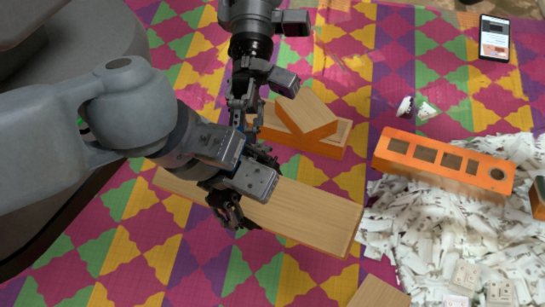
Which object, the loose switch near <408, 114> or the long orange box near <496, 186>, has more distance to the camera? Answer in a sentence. The loose switch, it's more distant.
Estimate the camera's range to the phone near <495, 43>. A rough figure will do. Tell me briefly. 141 cm from the camera.
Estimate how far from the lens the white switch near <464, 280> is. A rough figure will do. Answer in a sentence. I'd say 94 cm.
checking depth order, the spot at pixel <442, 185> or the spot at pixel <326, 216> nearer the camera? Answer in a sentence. The spot at pixel <326, 216> is closer.
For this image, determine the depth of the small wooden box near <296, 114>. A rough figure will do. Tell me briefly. 114 cm.
